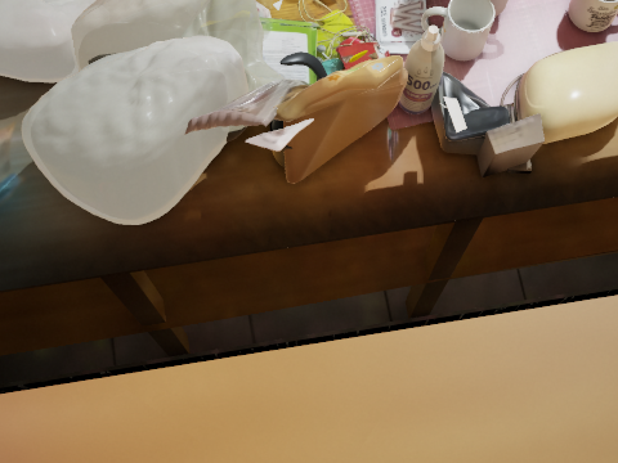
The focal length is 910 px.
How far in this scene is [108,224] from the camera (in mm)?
1505

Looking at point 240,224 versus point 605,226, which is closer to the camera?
point 240,224

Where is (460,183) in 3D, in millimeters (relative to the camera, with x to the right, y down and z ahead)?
(255, -81, 1525)

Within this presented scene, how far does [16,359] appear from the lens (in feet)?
7.357

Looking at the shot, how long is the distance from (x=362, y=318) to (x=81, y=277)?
95.3 cm

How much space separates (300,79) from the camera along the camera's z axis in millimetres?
1505

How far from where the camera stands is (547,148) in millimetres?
1543

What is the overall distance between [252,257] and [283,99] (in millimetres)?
631

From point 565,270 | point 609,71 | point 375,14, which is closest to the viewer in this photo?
point 609,71

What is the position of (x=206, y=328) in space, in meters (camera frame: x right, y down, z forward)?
(-0.255, 0.242, 2.266)

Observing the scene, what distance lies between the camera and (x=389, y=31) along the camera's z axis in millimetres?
1605

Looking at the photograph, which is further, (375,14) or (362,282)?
(362,282)

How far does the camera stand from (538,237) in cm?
192.9

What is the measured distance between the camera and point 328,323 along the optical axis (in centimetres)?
227.1

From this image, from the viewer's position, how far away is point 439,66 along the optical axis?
1400mm

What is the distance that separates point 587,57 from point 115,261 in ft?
2.812

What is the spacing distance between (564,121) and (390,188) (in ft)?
0.993
